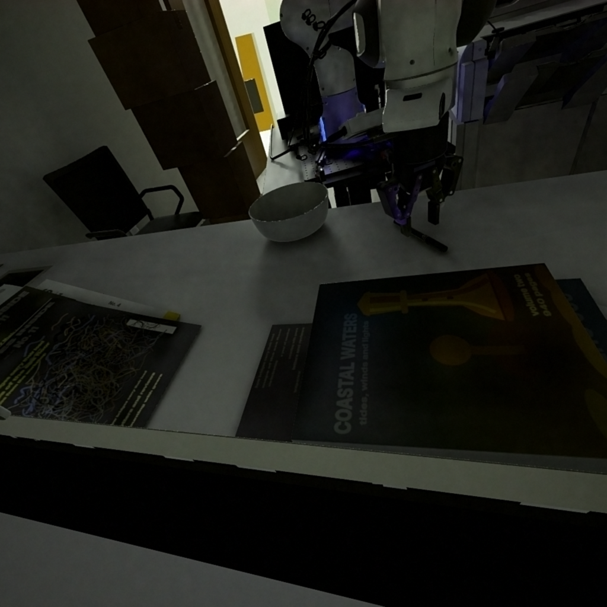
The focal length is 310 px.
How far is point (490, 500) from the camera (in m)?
0.177
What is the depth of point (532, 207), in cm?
53.2
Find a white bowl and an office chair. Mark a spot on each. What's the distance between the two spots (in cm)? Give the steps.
White bowl: at (268, 213), depth ≈ 70.8 cm
Office chair: at (75, 184), depth ≈ 160.2 cm
Difference across the image ≈ 117.5 cm
Depth difference = 160.2 − 70.8 = 89.4 cm
Distance = √(difference across the image² + depth difference²) = √(117.5² + 89.4²) = 147.6 cm
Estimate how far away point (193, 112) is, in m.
1.613
